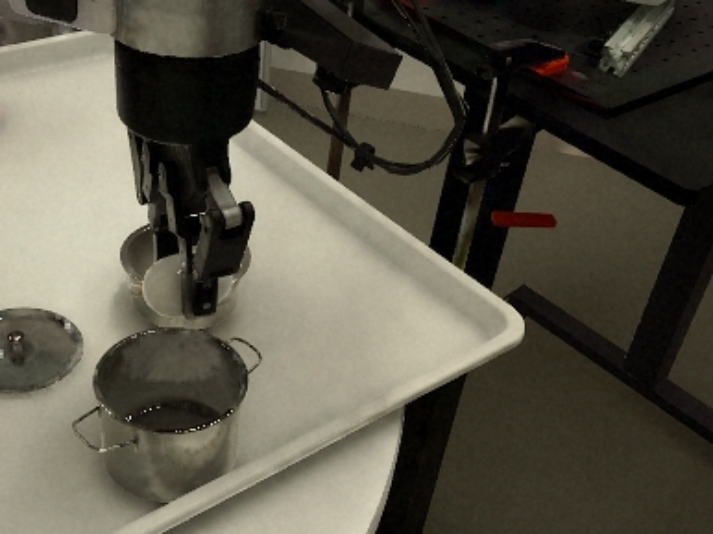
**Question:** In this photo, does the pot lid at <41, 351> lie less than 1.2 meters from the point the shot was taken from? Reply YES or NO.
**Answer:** YES

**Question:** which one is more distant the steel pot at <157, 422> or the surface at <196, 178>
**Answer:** The steel pot at <157, 422>

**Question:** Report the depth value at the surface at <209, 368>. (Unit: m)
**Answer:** Approx. 0.642 meters

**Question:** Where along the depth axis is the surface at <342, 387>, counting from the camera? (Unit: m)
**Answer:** Approx. 0.705 meters

